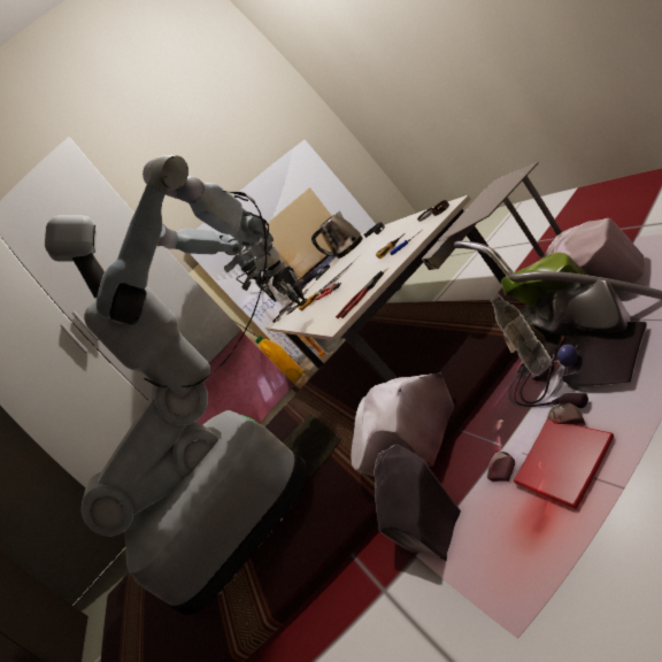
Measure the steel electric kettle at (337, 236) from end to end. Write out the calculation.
Physical span ≈ 18.5 cm
Edges: (320, 252), (351, 224)
Span in pixels = √((351 − 320)² + (252 − 224)²) = 42 px
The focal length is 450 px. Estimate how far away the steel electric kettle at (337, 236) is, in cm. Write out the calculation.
Depth = focal length × physical span / span in pixels = 450 × 18.5 / 42 = 198.2 cm
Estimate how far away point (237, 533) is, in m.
1.045
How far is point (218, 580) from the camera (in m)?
1.003
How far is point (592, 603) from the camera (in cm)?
51.5
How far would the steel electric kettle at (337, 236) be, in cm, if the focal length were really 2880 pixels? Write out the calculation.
Depth = focal length × physical span / span in pixels = 2880 × 18.5 / 42 = 1268.6 cm
